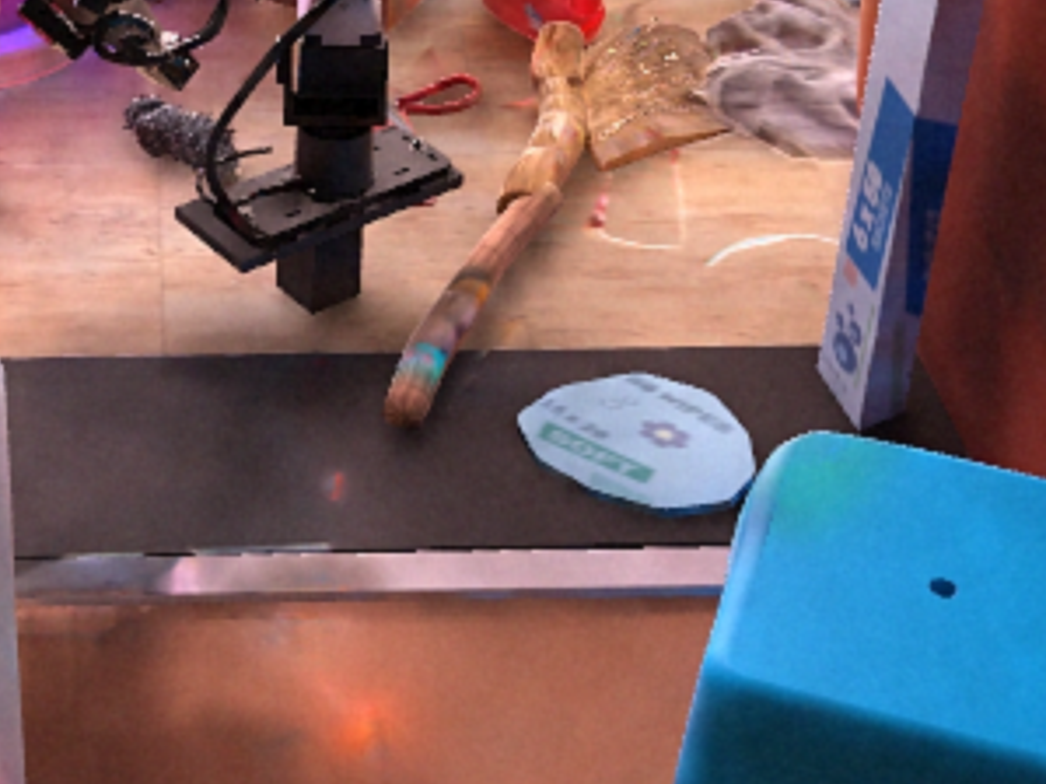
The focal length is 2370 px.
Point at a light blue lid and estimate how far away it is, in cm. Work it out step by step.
Position in the image: (620, 446)
Endpoints: (528, 409), (751, 473)
Size in the image = sqrt((751 - 528)**2 + (473 - 409)**2) = 232 px
True size ~ 17.5 cm
Distance from the camera = focal length * true size / size in the image = 2370 * 17.5 / 232 = 178.8 cm
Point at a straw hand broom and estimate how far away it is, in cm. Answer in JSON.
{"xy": [599, 89], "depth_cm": 218.7}
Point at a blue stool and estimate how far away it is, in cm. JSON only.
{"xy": [939, 610], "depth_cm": 136.6}
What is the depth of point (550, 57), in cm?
222.4
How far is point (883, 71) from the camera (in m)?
1.710
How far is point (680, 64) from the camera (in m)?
2.229
